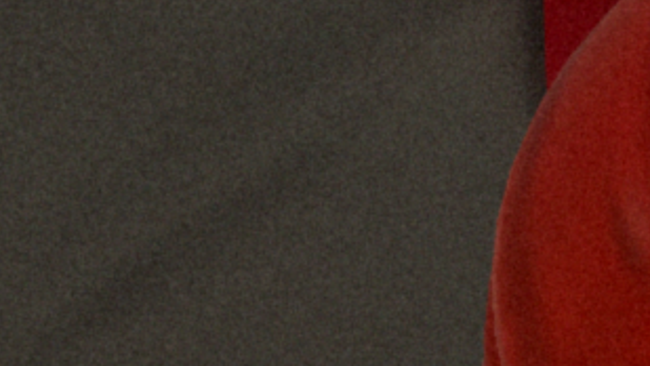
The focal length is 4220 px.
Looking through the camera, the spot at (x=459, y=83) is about six hundred sixteen millimetres away.
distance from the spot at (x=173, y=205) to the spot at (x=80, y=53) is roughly thirty millimetres
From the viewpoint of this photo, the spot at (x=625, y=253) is three hundred forty-nine millimetres away.
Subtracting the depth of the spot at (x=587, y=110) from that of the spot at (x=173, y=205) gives two hundred forty-three millimetres.
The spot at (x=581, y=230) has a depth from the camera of three hundred fifty-six millimetres.
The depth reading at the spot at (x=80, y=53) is six hundred eighteen millimetres.
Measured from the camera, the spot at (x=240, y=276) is five hundred ninety-seven millimetres away.
